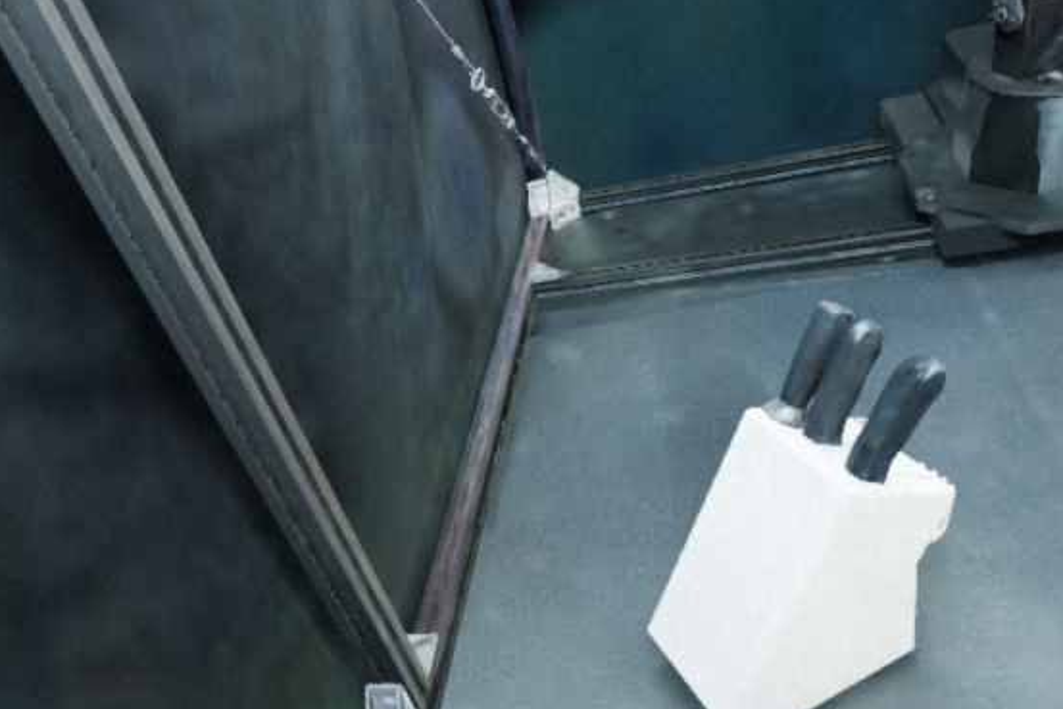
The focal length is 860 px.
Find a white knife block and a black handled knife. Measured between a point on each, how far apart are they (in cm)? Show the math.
White knife block: pixel (819, 565), depth ≈ 35.7 cm
Black handled knife: pixel (873, 439), depth ≈ 34.2 cm
Difference across the image ≈ 5.5 cm
Depth difference = 35.7 - 34.2 = 1.5 cm
Straight-line distance = √(difference across the image² + depth difference²) = √(5.5² + 1.5²) = 5.7 cm
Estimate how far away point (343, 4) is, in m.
0.507
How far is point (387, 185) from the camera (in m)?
0.545
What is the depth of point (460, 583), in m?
0.526
